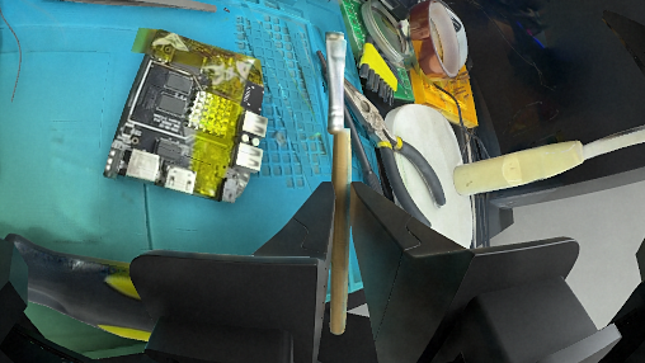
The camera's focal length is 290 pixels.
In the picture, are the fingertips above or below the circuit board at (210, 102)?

The fingertips appear below the circuit board at (210, 102) in the picture.

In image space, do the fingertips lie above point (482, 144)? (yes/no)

No.

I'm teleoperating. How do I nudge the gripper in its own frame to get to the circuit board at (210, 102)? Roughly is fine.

It's 7 centimeters left, 2 centimeters up and 6 centimeters forward.

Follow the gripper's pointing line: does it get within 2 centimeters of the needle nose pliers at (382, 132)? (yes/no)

no

